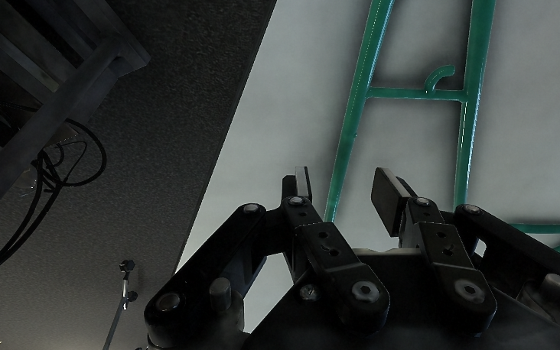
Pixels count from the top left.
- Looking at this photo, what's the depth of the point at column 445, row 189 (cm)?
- ~20.2 cm
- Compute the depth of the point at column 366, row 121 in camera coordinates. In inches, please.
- ~6.3 in
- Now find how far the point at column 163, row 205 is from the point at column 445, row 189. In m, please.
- ~1.479 m
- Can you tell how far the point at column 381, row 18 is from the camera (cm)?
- ~11.2 cm
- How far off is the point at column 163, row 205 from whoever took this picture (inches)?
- ~59.4 in
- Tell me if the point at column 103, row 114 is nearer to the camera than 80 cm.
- No
